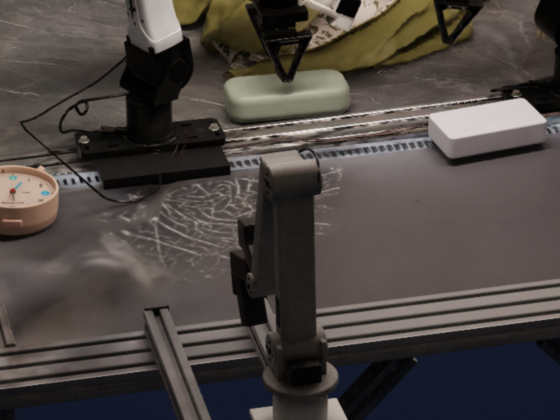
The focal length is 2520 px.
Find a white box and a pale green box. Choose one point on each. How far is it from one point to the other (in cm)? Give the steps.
White box: pixel (457, 129), depth ≈ 339.1 cm
Pale green box: pixel (316, 86), depth ≈ 351.7 cm
Difference in the image plane ≈ 19.8 cm
Depth difference = 351.7 - 339.1 = 12.6 cm
Distance = √(difference in the image plane² + depth difference²) = √(19.8² + 12.6²) = 23.5 cm
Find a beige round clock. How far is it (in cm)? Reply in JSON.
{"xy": [34, 199], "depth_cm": 325.0}
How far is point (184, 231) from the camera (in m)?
3.25
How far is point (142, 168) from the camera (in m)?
3.37
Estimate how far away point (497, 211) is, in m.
3.28
